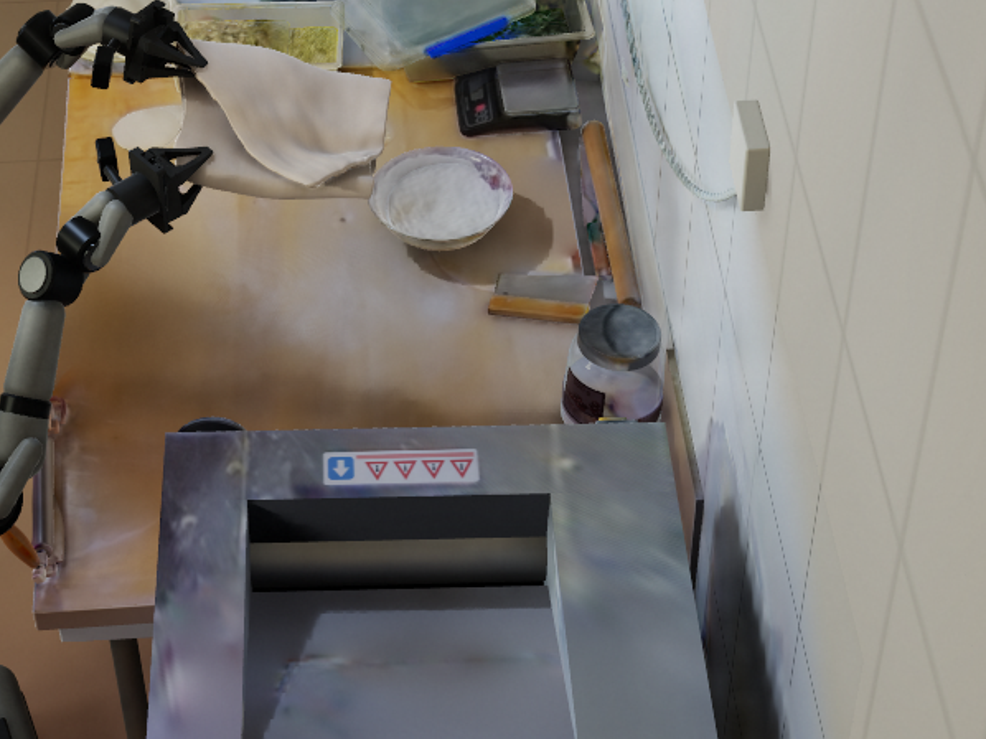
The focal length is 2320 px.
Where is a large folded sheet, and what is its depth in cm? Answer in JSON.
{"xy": [266, 124], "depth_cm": 298.5}
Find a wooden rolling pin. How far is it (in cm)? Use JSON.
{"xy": [615, 249], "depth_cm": 357.8}
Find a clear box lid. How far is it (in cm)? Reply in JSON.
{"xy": [450, 12], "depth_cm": 386.5}
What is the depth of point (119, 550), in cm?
314.9
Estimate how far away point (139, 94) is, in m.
3.905
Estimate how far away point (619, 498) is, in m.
2.669
